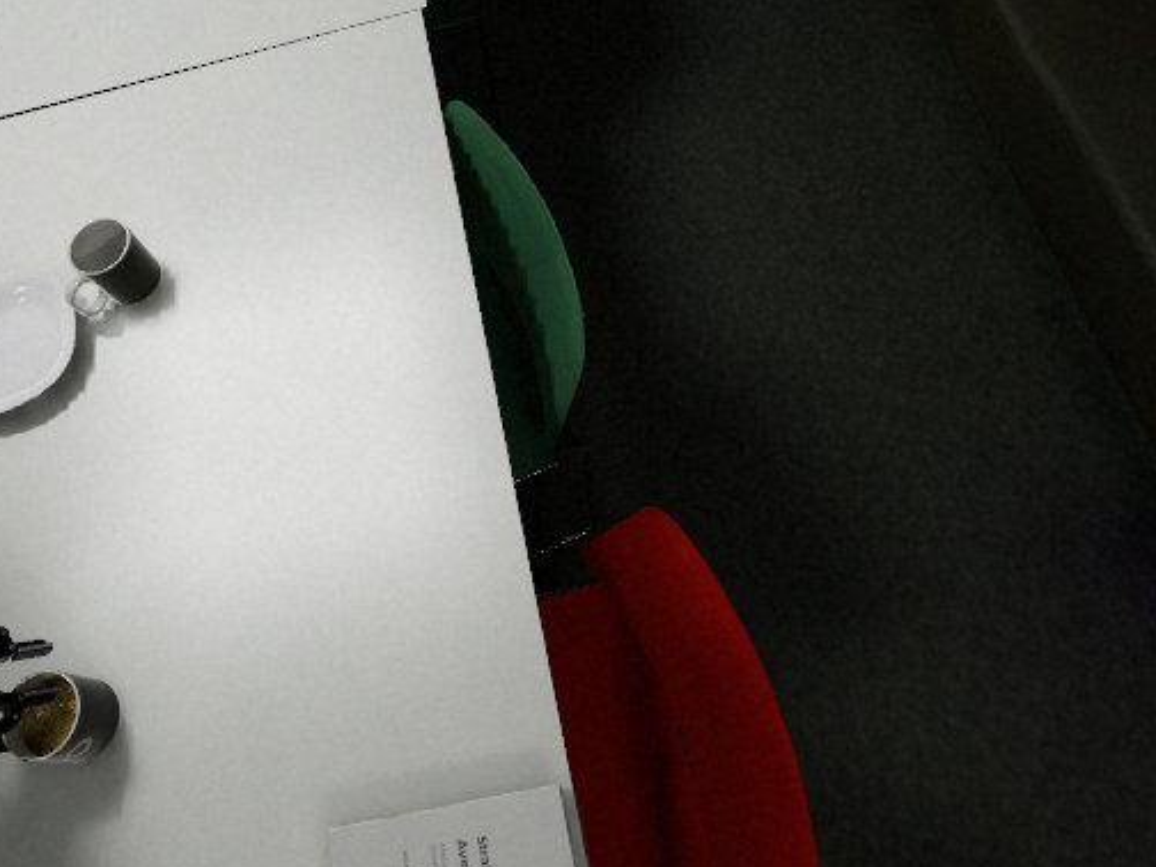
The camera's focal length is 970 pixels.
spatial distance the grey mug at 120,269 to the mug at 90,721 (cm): 54
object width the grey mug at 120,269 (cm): 12
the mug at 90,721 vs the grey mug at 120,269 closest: mug
